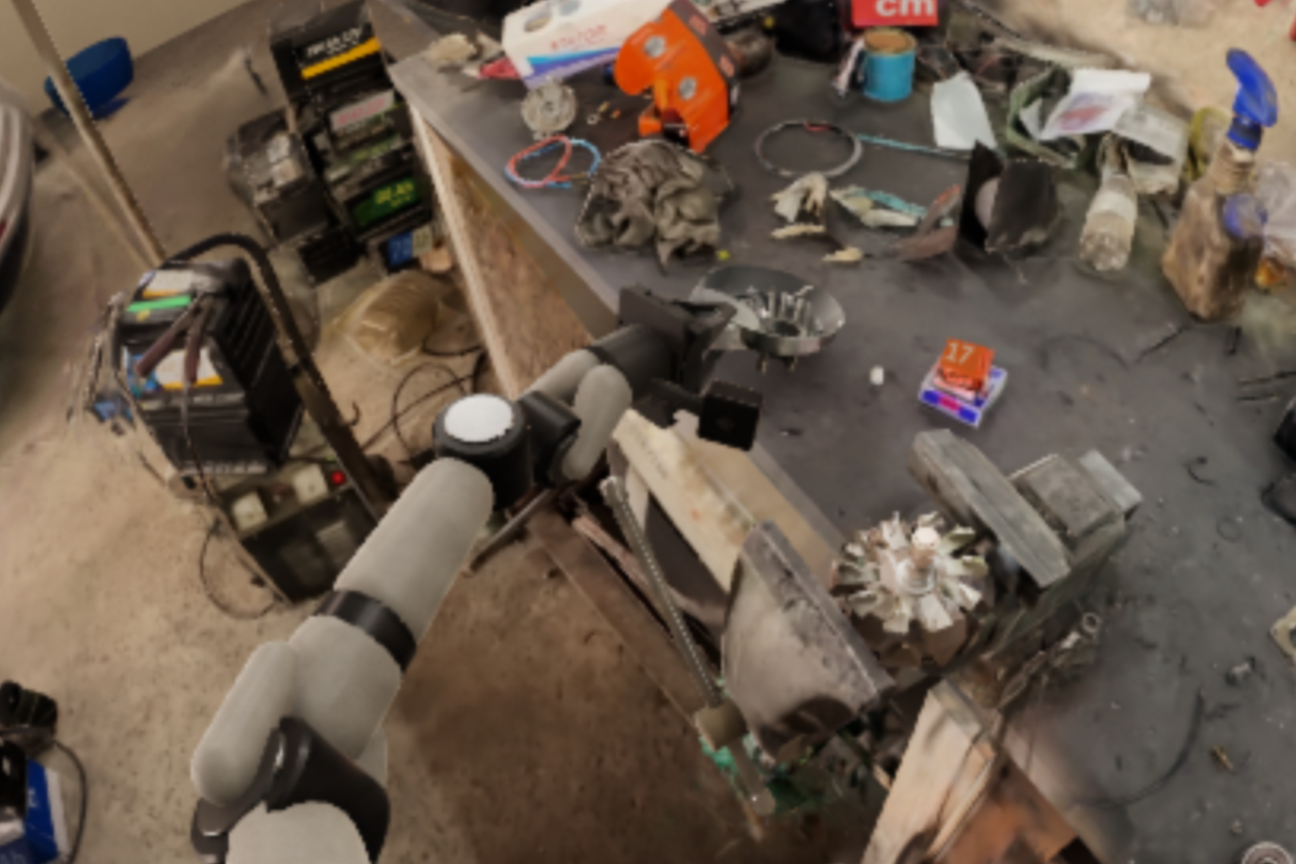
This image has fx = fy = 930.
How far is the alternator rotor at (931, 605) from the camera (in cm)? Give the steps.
Real size ≈ 9.1 cm
Endpoints: (876, 527), (965, 652)
Size in the image = √((965 − 876)² + (652 − 527)²) = 153 px
Depth = focal length × real size ÷ size in the image = 930 × 9.1 ÷ 153 = 55.3 cm
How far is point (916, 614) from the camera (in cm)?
51.2
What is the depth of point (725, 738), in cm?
56.2
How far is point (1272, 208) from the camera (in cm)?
80.0
